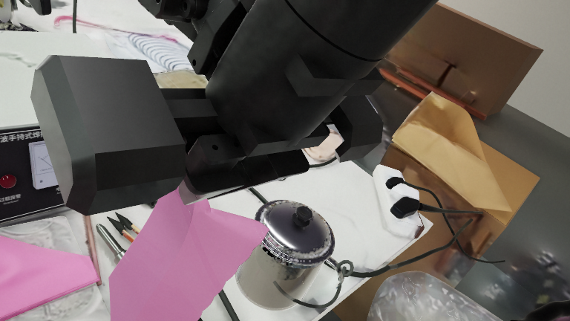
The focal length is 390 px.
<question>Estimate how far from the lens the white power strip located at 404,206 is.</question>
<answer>Roughly 72.1 cm</answer>
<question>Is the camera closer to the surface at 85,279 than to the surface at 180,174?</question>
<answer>No</answer>
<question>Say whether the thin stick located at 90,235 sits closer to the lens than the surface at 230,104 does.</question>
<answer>No</answer>
